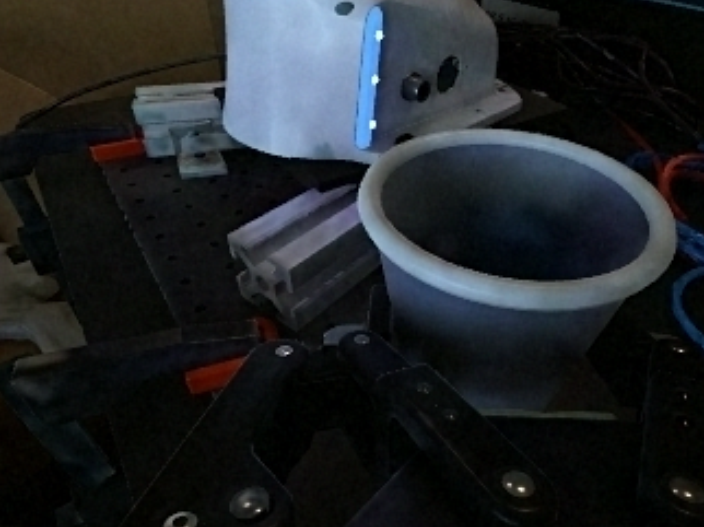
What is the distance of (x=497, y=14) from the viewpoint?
1.937ft

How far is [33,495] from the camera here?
74.6 cm

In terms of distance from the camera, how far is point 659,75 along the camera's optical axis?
47.2 centimetres

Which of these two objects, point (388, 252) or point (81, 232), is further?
point (81, 232)

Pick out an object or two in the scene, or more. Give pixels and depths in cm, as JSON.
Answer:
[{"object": "plastic cup", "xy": [521, 296], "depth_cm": 9.5}]

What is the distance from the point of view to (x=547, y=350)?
115 millimetres

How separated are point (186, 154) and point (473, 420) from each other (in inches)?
14.10

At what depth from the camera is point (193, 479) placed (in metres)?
0.079

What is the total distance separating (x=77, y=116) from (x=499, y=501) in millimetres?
541

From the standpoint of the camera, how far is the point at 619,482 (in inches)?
2.94

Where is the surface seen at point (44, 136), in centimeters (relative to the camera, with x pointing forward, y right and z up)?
(36.3, -21.9, 9.3)

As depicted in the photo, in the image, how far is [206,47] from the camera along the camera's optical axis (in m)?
1.396

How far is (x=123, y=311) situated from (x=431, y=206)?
198 mm

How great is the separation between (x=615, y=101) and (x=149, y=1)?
47.02 inches

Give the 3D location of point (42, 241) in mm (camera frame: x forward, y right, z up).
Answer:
(409, -246, 19)

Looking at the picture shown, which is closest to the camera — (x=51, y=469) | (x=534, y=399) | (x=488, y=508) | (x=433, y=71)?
(x=488, y=508)

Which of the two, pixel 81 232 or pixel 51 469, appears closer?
pixel 81 232

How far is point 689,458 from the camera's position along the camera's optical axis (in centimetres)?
7.0
